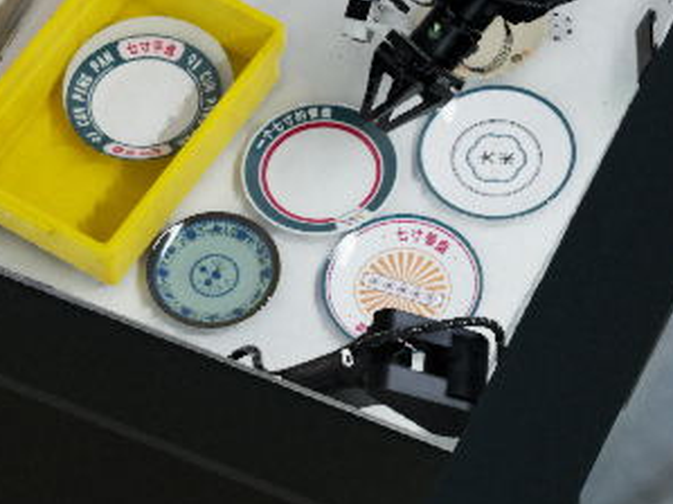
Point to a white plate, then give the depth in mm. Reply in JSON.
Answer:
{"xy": [512, 140], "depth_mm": 4107}

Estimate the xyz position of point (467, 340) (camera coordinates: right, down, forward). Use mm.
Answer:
(128, 88, 3507)

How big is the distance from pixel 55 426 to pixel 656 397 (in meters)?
1.143

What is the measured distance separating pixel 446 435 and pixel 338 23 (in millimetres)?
834

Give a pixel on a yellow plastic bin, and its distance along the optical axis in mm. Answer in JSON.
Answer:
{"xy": [25, 147], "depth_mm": 4144}

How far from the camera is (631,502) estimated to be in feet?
12.666

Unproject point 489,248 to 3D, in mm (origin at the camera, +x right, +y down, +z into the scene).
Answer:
(174, -4, 4041)

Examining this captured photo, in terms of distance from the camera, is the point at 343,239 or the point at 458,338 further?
the point at 343,239

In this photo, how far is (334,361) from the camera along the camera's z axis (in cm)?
351.7

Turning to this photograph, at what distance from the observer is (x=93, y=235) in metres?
4.077

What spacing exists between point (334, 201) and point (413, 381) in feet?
2.118

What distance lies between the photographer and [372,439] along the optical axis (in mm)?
2886

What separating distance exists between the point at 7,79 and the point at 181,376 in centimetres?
119.0

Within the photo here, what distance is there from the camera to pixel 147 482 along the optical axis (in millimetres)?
2954

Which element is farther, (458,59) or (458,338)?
(458,59)

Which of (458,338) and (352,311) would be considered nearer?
(458,338)

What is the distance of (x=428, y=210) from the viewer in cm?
407.1

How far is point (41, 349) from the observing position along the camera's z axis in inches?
119.63

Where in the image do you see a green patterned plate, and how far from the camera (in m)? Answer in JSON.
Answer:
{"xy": [196, 280], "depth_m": 4.035}

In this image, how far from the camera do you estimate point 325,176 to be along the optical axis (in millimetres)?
4095
